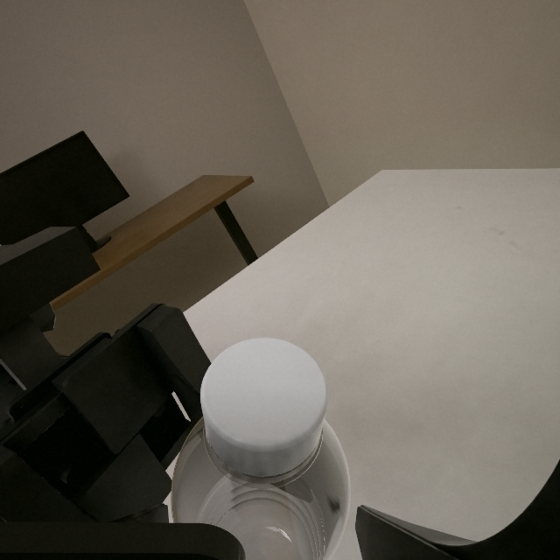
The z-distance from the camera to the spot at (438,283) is 45.9 cm.
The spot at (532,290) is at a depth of 38.4 cm.
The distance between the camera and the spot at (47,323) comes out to 21.7 cm.
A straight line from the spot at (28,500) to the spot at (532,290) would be 45.5 cm long.
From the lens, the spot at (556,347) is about 32.2 cm away.
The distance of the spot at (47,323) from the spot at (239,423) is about 19.8 cm.
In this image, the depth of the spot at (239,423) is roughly 7.2 cm.
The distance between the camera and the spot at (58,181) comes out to 163.4 cm.
